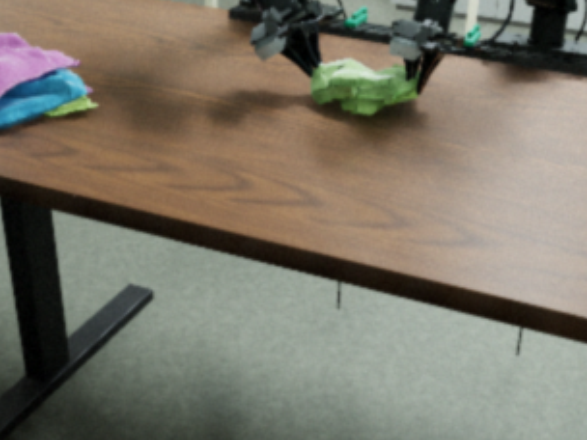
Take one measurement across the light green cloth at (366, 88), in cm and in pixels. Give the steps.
Actual size ≈ 16.2 cm
Opposite edges: (310, 83), (416, 93)
Apparent size = √((416 − 310)² + (93 − 83)²) = 106 px
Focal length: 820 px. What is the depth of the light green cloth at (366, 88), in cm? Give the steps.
Depth = focal length × actual size ÷ apparent size = 820 × 16.2 ÷ 106 = 125.3 cm
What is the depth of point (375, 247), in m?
0.884
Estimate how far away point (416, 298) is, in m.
0.848
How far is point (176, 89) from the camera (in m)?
1.274
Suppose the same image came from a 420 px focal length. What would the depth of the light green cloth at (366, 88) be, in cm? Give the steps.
Depth = focal length × actual size ÷ apparent size = 420 × 16.2 ÷ 106 = 64.2 cm
